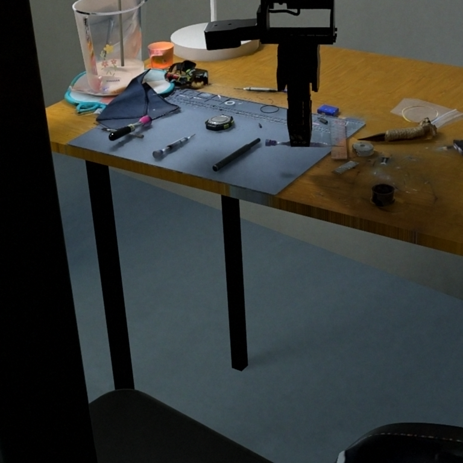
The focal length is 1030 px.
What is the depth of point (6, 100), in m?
1.16
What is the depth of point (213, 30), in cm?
140.1
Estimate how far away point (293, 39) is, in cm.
139.2
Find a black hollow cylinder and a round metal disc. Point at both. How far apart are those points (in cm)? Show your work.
Black hollow cylinder: at (383, 196), depth ≈ 137.3 cm
Round metal disc: at (362, 146), depth ≈ 153.7 cm
Gap in the image plane ≈ 8.0 cm
Depth gap = 153.7 - 137.3 = 16.4 cm
Total distance = √(gap in the image plane² + depth gap²) = √(8.0² + 16.4²) = 18.2 cm
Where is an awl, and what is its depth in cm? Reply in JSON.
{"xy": [410, 134], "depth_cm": 155.7}
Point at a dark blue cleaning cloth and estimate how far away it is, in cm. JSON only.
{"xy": [134, 93], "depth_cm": 174.4}
